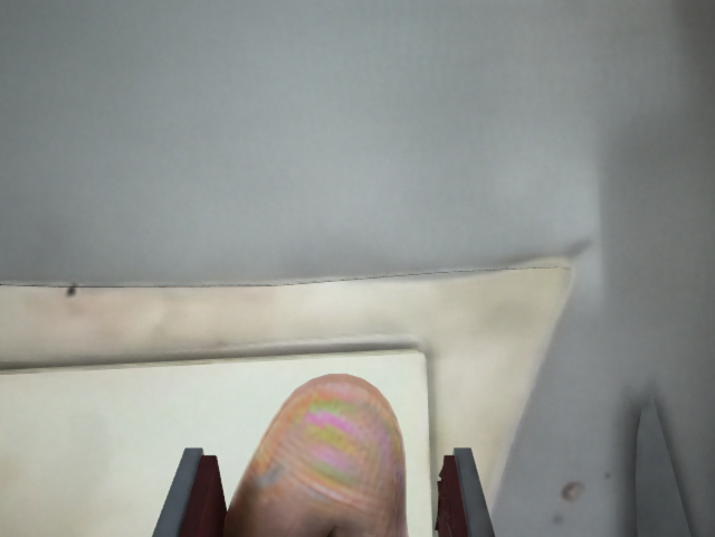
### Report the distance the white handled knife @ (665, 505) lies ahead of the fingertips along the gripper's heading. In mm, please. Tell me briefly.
Roughly 77 mm ahead of the tips.

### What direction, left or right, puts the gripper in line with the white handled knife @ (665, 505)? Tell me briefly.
I'm going with right.

